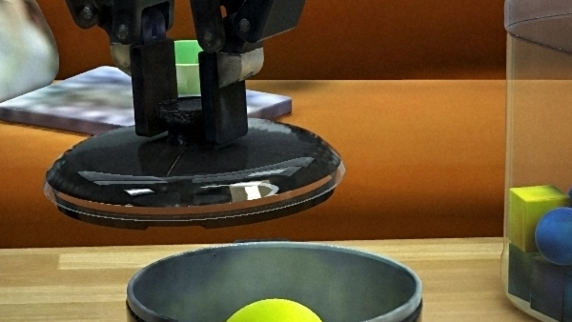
Am I right that pixel <135, 164> is closer to the camera than pixel <361, 235>, or not?
A. No
B. Yes
B
What distance separates pixel <301, 224> from the camera?
A. 106.2 in
B. 55.3 in
C. 28.8 in
D. 15.0 in
A
What's the camera depth reading for the black pot lid seen at <184, 173>?
A. 34.5 in
B. 17.2 in
C. 69.3 in
A
Let me know whether pixel <104, 120> is farther from the camera than 200 in.
A. Yes
B. No
B
I want to know how far pixel <236, 148> is from the camera.
A. 91.8 in
B. 57.2 in
C. 35.6 in
C
What is the distance between the camera and pixel <316, 279>?
A. 103.7 in
B. 39.9 in
C. 64.3 in
B
Quick one: depth of pixel <355, 312>?
A. 5.8 in
B. 39.6 in
C. 11.1 in
D. 20.9 in
B
